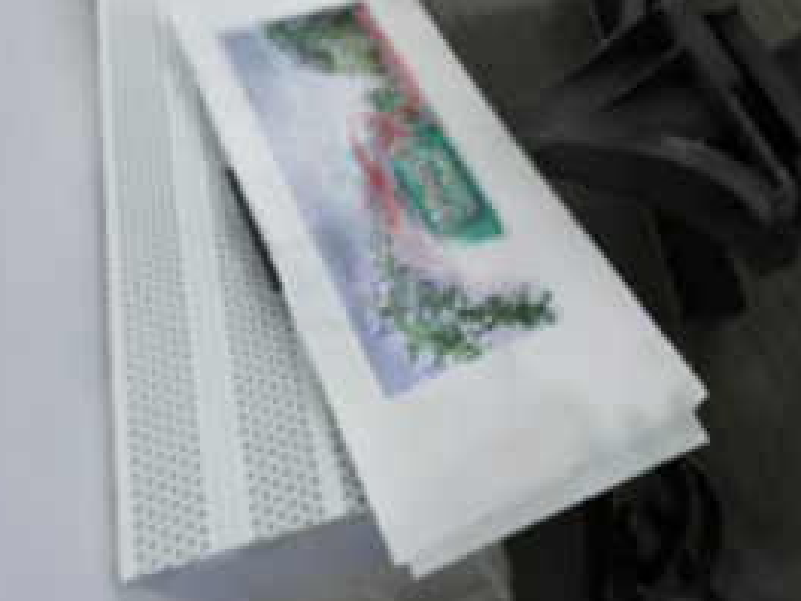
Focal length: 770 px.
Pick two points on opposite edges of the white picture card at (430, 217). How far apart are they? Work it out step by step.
Actual size ≈ 12.6 cm
Edge pixels: (273, 288), (536, 171)
Size in the image = √((536 − 273)² + (288 − 171)²) = 288 px
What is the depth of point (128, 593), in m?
0.276
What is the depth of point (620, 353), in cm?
30.3
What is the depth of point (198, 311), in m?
0.310
